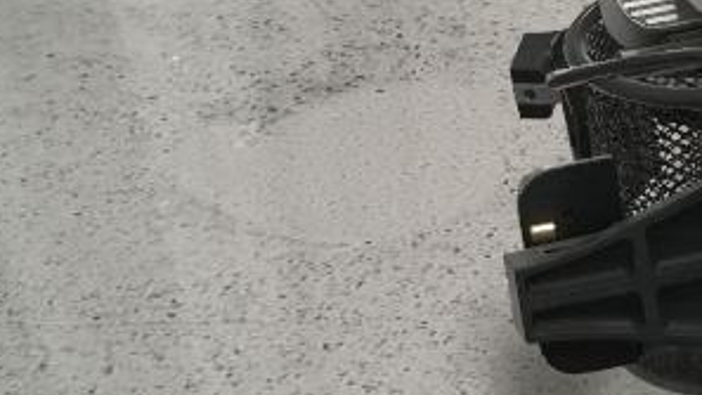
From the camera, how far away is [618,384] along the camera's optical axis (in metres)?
1.187

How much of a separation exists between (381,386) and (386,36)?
0.926 feet

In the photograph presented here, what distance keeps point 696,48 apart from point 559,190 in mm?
103

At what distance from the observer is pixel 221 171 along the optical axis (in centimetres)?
136.5

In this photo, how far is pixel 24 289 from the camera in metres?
1.297

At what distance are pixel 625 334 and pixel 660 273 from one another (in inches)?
0.71

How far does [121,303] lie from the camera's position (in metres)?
1.279

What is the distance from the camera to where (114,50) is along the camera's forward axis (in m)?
1.477

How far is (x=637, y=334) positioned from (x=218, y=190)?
42.8 cm

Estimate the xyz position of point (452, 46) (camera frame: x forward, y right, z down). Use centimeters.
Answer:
(144.2, 3.9, -5.8)

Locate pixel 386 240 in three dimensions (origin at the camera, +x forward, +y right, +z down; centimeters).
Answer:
(129.9, 1.2, 1.5)

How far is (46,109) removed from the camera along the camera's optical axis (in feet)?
4.701

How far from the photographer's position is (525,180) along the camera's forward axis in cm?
95.7

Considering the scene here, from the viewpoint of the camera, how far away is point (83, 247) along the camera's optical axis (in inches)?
52.04

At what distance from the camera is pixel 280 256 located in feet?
4.255

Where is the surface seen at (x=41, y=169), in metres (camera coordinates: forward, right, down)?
(1.385, -0.114, -0.010)
